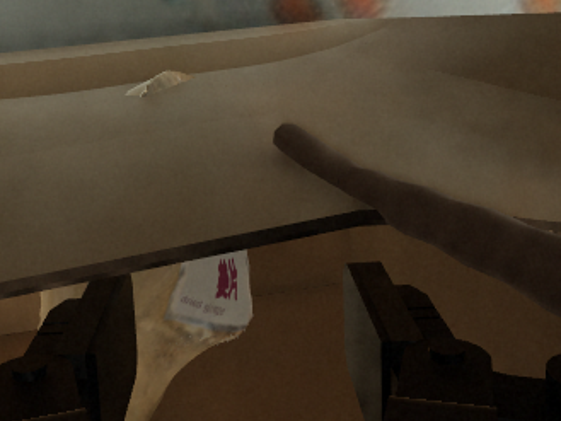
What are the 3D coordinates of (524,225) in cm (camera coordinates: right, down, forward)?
(1.2, 0.1, 3.9)

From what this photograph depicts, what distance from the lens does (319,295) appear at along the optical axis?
320 millimetres

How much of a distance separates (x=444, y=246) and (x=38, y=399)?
78 mm

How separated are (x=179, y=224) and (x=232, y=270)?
0.579 feet

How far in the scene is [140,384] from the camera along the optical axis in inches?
8.49

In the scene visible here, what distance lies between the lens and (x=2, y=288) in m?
0.049

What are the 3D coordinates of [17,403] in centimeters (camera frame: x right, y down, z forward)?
(-3.4, 2.5, 10.6)

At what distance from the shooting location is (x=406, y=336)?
125 millimetres

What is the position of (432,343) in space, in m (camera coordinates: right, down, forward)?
(0.021, 0.019, 0.117)

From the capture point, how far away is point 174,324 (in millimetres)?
217

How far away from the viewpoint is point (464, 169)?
7.8cm

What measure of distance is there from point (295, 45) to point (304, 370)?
0.336 ft

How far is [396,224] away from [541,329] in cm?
13.2

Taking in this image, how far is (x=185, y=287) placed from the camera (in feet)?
0.697

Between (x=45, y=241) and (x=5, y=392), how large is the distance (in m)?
0.059

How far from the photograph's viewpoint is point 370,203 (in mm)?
55

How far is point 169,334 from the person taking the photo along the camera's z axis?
0.715 ft
